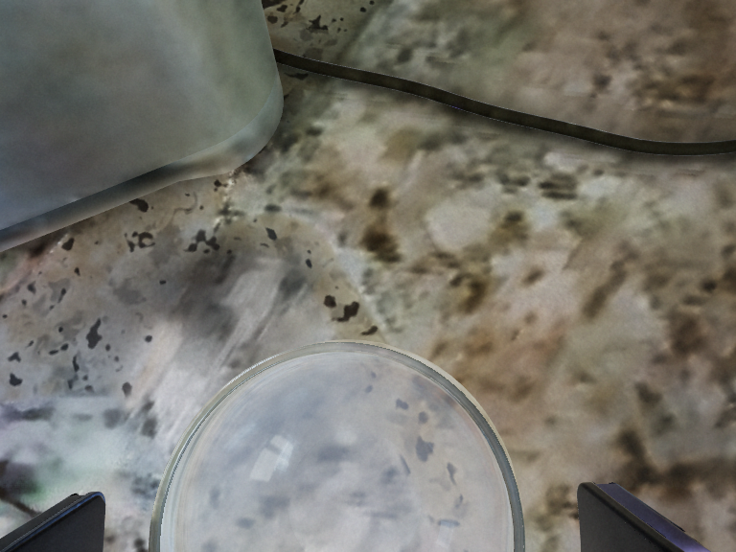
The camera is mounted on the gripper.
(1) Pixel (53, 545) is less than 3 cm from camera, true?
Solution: No.
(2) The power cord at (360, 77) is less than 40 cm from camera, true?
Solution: Yes.
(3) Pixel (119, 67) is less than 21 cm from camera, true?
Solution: Yes.
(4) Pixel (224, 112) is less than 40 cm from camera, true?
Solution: Yes.
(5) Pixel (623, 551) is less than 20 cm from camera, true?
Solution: Yes.
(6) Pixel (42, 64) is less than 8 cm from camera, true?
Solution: No.
